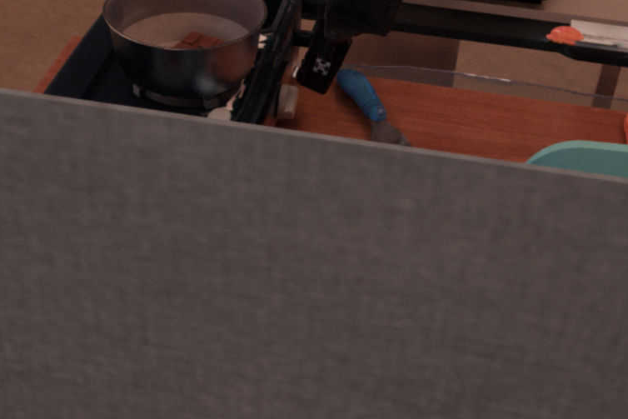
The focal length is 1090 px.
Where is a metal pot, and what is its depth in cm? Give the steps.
Location: (147, 16)
Opposite edges: (111, 35), (259, 35)
Apparent size = 259 - 111 = 148 px
Physical size: about 10.4 cm
Distance from the camera = focal length * physical size / apparent size = 1090 * 10.4 / 148 = 76.6 cm
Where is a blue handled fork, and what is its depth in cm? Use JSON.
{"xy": [371, 106], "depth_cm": 85.2}
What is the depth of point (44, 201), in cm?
53.7
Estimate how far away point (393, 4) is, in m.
0.748
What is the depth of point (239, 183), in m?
0.507
